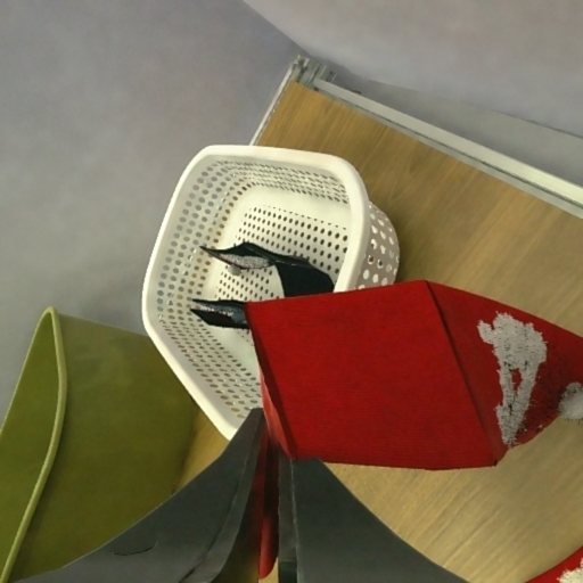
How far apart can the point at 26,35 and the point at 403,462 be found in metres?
0.582

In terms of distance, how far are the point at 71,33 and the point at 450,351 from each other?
55.6 cm

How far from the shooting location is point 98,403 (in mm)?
458

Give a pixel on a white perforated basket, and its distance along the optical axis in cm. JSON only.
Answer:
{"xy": [355, 212], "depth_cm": 27.7}

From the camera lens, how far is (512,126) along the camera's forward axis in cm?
34.6

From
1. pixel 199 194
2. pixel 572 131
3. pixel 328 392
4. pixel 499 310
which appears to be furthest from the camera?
pixel 199 194

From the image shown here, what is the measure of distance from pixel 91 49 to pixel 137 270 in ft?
1.042

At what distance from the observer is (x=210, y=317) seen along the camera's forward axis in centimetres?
46.0

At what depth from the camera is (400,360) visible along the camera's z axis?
0.128 m

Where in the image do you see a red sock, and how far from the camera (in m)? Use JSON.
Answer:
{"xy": [446, 412], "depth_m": 0.120}

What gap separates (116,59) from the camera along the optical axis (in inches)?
19.93

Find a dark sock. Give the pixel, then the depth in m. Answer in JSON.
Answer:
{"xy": [220, 318], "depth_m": 0.469}

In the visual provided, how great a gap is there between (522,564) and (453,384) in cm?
18.8

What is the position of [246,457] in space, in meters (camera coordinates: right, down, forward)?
(-0.010, 0.036, 0.090)

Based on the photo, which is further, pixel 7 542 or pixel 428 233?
pixel 7 542

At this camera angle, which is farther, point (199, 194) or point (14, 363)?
point (14, 363)

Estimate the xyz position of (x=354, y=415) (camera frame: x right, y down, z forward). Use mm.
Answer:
(16, 32, 106)

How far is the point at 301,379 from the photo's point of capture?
109 millimetres

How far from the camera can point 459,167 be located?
1.075 ft

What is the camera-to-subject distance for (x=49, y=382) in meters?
0.662
